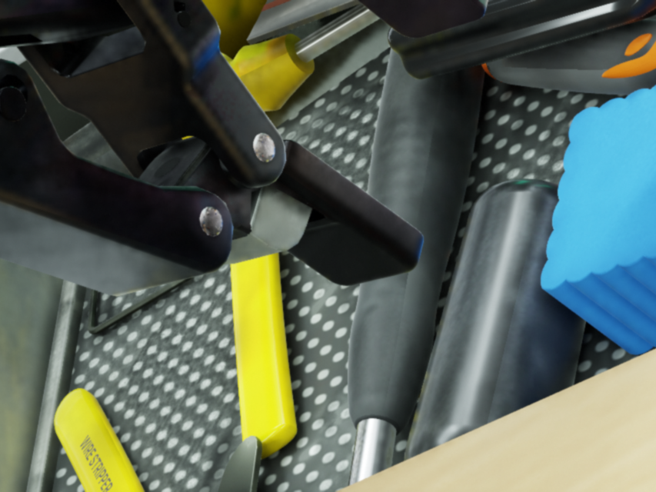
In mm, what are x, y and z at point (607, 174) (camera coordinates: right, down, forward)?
(58, -15, 557)

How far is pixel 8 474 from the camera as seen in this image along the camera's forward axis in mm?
698

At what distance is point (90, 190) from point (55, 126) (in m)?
0.328

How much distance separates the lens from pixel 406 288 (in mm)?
605

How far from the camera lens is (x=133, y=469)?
67.1 cm

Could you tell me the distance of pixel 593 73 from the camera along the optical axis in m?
0.606

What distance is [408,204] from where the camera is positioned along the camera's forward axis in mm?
617

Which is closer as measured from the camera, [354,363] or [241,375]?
[354,363]

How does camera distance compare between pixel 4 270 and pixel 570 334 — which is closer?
pixel 570 334

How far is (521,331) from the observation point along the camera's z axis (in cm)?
55.8

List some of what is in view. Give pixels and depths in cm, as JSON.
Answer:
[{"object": "thin black hex key", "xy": [90, 326], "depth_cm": 72.4}, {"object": "yellow handled pliers", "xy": [254, 354], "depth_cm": 65.0}]

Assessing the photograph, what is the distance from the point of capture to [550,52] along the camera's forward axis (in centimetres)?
61.7

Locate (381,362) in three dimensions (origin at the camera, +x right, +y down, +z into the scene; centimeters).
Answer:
(1.2, 2.6, 59.4)

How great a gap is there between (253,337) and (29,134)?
0.753 feet

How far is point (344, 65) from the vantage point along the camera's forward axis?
71.1 cm

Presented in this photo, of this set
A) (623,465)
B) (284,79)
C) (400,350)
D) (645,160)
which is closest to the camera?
(623,465)

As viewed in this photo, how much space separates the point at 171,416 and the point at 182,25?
242 millimetres

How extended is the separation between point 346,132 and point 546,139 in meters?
0.077
